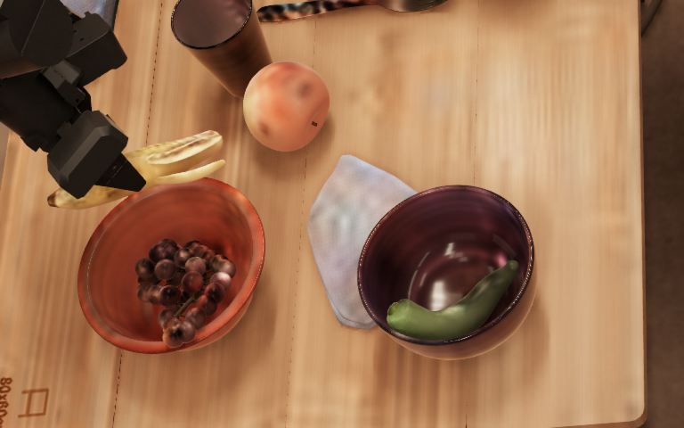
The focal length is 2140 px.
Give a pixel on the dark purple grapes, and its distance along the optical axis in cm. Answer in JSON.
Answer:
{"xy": [173, 261], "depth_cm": 178.1}

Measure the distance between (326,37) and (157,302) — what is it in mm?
307

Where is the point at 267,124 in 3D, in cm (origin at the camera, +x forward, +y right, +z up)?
(182.1, -6.3, 7.6)

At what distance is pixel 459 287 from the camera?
5.712 feet

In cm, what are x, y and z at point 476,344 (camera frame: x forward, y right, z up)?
(164.9, 10.3, -10.0)

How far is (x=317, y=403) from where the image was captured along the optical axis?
5.703 feet

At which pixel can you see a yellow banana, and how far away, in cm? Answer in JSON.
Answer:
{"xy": [179, 153], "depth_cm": 173.6}

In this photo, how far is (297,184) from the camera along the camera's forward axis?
1855 mm

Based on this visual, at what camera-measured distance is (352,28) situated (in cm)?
192.2

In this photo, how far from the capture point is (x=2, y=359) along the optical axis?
185.8 centimetres

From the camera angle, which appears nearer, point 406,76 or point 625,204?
point 625,204

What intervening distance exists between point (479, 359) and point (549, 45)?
301 mm

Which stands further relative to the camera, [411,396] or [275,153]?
[275,153]

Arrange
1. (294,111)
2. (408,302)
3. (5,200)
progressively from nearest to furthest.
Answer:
(408,302), (294,111), (5,200)

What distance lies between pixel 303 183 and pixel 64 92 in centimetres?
26.8

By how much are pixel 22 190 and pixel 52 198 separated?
214 millimetres

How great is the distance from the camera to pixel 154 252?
180.6 cm

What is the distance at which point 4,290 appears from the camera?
1895 mm

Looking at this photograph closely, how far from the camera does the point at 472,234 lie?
174.2cm
